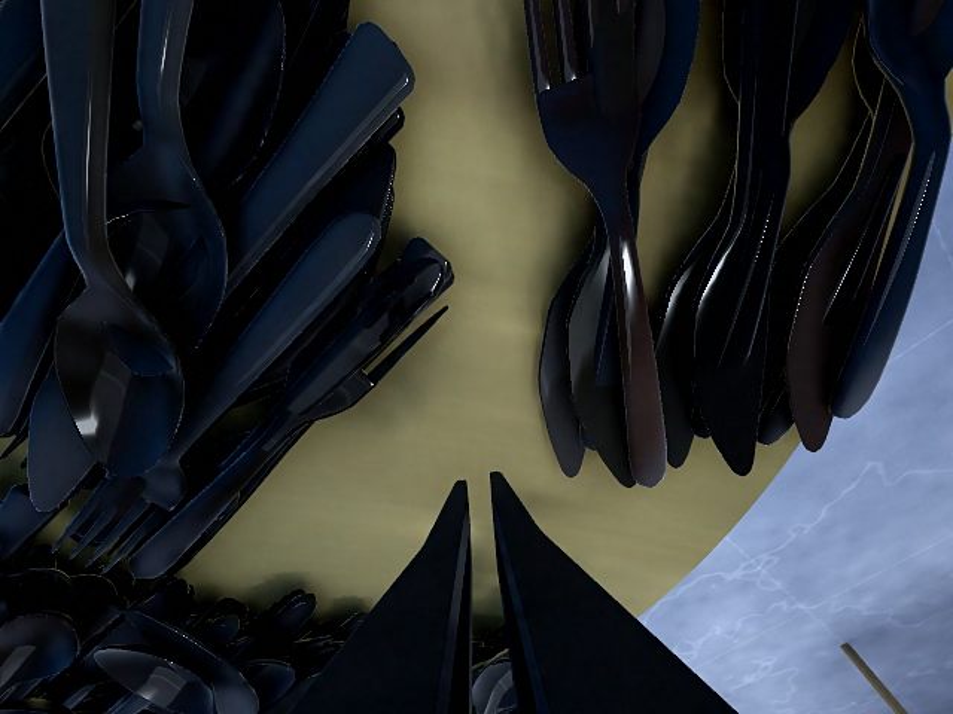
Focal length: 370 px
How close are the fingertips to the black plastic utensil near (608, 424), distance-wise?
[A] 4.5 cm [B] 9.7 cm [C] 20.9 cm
[A]
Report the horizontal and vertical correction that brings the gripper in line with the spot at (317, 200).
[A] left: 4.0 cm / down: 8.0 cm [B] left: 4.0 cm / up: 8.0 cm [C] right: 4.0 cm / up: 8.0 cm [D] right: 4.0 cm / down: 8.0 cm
[B]
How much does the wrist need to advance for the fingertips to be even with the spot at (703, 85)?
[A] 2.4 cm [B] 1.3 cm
[A]
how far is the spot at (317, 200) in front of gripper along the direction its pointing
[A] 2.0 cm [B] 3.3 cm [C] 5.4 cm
[A]
